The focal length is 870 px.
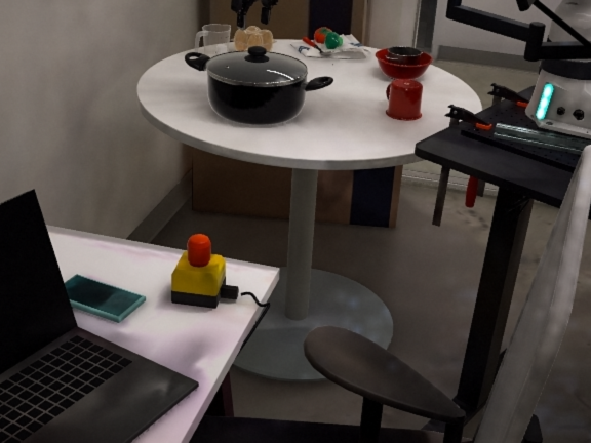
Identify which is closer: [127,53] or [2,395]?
[2,395]

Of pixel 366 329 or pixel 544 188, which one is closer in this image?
pixel 544 188

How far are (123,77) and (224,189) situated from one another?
28.33 inches

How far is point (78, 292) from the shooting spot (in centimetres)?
139.7

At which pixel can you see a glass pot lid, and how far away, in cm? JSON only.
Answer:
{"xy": [269, 72], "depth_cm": 204.6}

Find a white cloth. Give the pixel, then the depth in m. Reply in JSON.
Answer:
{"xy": [351, 46], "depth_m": 2.622}

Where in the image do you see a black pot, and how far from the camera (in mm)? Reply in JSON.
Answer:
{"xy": [247, 103], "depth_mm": 2033}

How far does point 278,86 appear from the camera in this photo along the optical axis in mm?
2025

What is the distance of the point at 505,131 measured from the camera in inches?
71.84

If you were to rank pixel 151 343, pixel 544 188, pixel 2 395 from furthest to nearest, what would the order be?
pixel 544 188 > pixel 151 343 > pixel 2 395

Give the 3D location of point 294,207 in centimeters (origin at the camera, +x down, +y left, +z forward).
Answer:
(-3.9, 0.1, 246.6)

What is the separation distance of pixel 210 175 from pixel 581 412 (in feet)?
5.074

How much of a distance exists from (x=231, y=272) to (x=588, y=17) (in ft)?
2.869

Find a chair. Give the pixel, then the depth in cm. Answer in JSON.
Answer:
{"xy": [393, 383], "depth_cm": 137.2}

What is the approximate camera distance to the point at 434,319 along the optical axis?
273.8cm

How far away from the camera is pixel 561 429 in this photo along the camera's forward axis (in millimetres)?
2310

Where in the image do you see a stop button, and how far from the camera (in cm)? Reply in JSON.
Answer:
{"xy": [188, 287], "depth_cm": 138.2}

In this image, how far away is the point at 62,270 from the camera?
4.837 ft

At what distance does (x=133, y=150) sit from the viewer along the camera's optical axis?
281.5cm

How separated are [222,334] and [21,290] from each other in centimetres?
30.2

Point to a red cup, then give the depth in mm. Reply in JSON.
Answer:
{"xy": [401, 93], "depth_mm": 2138}

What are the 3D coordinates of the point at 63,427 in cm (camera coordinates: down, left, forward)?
(26.4, 29.9, 112.3)

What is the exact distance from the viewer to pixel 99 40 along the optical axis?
2.451 m
